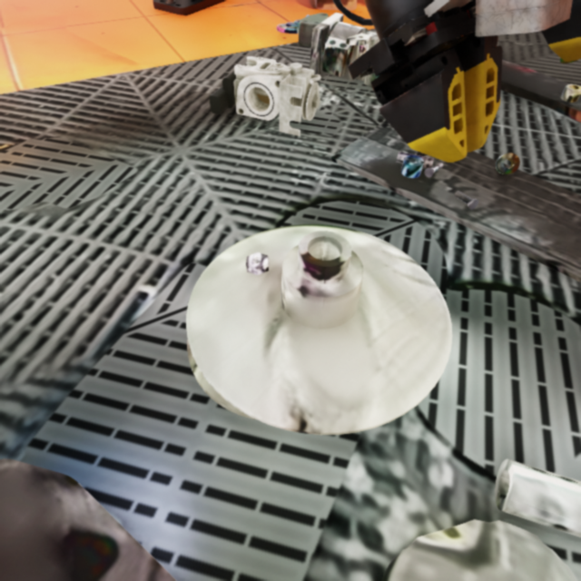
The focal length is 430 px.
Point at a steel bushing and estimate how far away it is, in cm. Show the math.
Location: (542, 499)
Edge pixels: (533, 521), (550, 472)
Size in the image = √((550 − 533)² + (521 − 472)²) = 52 px
Physical size ≈ 2.4 cm
Depth = focal length × physical size ÷ size in the image = 430 × 2.4 ÷ 52 = 19.8 cm
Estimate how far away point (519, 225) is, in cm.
35.2
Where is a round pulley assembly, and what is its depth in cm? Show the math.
Location: (350, 360)
Edge pixels: (187, 329), (451, 329)
Size in the image = 451 − 187 = 264 px
Physical size ≈ 13.2 cm
Depth = focal length × physical size ÷ size in the image = 430 × 13.2 ÷ 264 = 21.5 cm
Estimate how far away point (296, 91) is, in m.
0.42
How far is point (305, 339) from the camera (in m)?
0.20
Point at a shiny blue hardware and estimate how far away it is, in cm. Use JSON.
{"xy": [415, 169], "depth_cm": 38.6}
